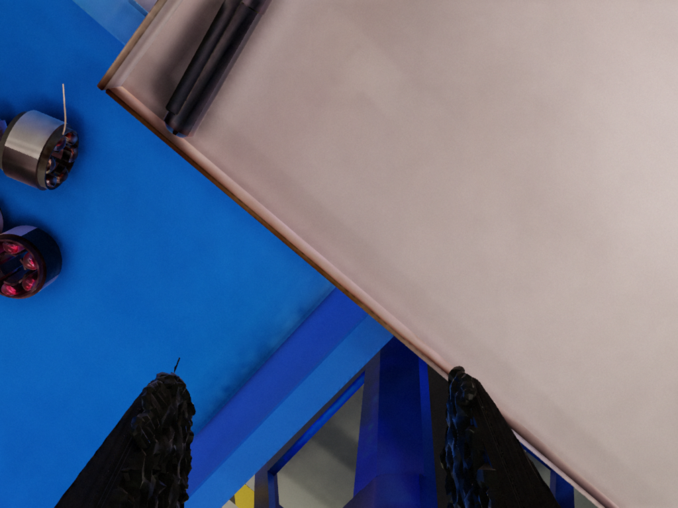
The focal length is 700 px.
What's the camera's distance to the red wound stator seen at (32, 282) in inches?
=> 14.1 in
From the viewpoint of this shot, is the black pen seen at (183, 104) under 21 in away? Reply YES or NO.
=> YES
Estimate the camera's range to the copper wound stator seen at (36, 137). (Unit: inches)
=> 12.9 in
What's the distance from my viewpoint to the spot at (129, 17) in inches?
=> 10.7 in
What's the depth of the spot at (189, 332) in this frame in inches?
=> 15.3 in
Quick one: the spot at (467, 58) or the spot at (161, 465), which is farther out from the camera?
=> The spot at (467, 58)
